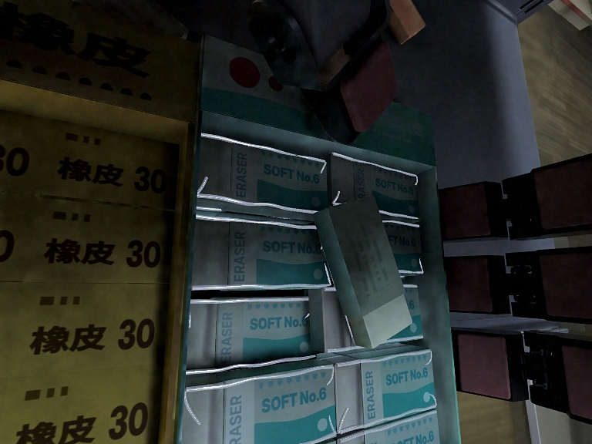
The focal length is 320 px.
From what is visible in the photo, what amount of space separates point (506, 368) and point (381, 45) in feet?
0.432

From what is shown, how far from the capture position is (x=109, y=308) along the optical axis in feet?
0.313

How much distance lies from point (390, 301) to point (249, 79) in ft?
0.316

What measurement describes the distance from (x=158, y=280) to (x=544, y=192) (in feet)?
0.491

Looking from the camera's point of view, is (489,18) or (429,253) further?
(489,18)

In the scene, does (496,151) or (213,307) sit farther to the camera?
(496,151)

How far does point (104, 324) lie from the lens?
9.4cm

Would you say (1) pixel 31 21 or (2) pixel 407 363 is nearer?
(1) pixel 31 21

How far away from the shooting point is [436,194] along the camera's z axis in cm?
15.4

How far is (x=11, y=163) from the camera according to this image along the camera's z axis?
0.091 meters

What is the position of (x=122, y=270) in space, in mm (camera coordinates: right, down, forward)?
(-54, 15, 99)

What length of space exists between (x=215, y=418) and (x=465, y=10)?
0.343 meters

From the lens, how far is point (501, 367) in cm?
13.1

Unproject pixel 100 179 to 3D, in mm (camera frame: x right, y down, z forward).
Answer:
(-62, -13, 101)

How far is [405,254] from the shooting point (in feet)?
0.477

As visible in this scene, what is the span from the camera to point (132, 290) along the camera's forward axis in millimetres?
99

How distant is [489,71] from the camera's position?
273 millimetres
